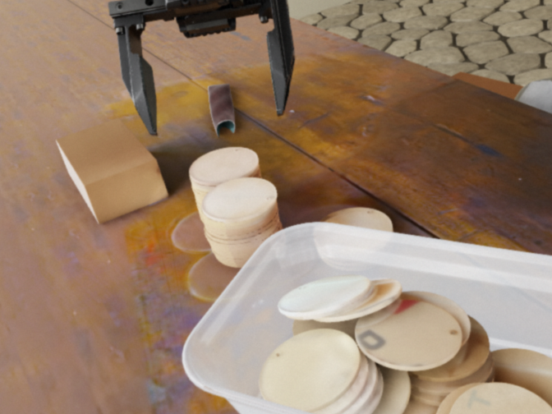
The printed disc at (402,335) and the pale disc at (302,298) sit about 58 mm from each other.
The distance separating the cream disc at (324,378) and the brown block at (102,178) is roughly 263 mm.
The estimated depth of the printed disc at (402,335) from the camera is 321 mm.
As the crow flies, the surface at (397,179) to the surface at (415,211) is 44 mm.
